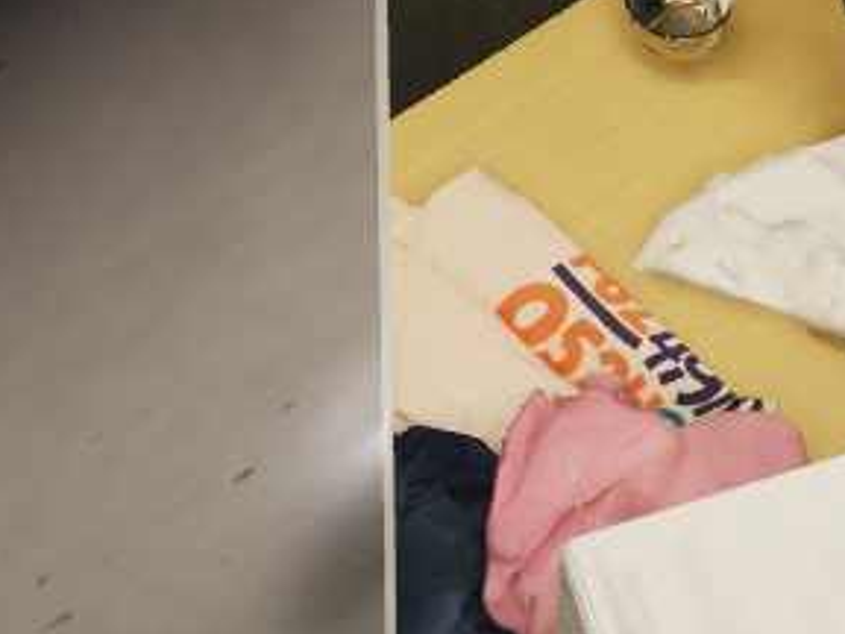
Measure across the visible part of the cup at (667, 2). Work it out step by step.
Actual span ≈ 7.8 cm
Edges: (624, 2), (733, 2)
Span in the image = 733 - 624 = 109 px
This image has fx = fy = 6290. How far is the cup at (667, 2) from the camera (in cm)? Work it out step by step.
Distance from the camera = focal length · actual span / span in the image = 6290 · 7.8 / 109 = 450.1 cm
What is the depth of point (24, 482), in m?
2.67
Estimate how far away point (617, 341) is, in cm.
442.9
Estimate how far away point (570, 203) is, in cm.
449.3
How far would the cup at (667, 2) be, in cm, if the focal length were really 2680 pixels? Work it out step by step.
Distance from the camera = focal length · actual span / span in the image = 2680 · 7.8 / 109 = 191.8 cm
